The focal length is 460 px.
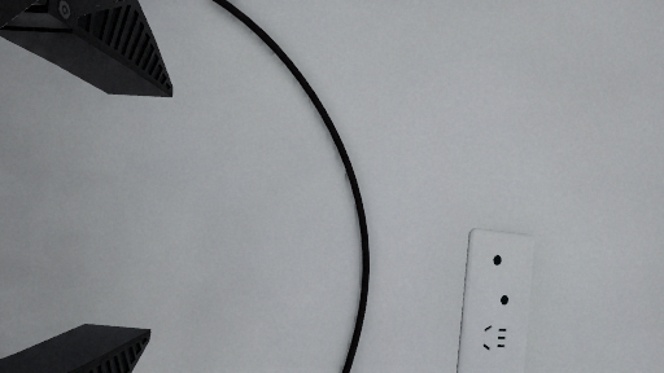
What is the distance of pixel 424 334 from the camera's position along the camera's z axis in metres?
0.352

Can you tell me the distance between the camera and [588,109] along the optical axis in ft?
1.356

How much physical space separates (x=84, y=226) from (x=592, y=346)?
41.7 cm

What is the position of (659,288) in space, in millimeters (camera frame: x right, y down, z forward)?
(311, 97, 439)

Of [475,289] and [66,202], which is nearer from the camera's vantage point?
[66,202]

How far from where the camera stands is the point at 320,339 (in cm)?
32.4

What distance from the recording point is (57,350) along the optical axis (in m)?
0.150

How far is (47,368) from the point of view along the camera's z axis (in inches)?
5.25

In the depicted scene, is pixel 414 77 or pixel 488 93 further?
pixel 488 93

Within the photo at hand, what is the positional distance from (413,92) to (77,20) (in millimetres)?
264

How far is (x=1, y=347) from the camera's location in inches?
10.24

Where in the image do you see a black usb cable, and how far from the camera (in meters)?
[366, 267], 0.331 meters

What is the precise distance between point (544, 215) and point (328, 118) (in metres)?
0.209

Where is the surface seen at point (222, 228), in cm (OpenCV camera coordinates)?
(-7.2, 2.8, 30.3)

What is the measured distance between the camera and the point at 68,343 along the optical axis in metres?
0.157

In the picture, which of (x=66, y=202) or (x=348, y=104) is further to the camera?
(x=348, y=104)

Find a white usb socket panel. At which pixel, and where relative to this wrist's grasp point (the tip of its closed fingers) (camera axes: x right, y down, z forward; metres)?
(506, 266), offset (0.222, 0.054, 0.171)

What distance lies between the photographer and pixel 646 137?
437 millimetres
